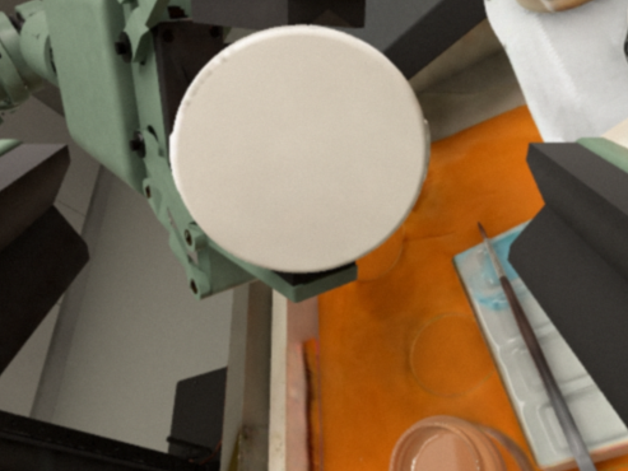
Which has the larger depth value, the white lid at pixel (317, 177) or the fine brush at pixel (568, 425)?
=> The fine brush.
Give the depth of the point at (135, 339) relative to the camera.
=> 192.5 cm.
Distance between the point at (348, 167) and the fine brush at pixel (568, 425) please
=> 27.9 cm.
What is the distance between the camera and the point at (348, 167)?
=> 12.0 cm.
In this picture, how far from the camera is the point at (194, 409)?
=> 104.9 cm.
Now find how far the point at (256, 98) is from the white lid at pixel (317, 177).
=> 2.2 cm.
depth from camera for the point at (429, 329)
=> 43.6 cm.
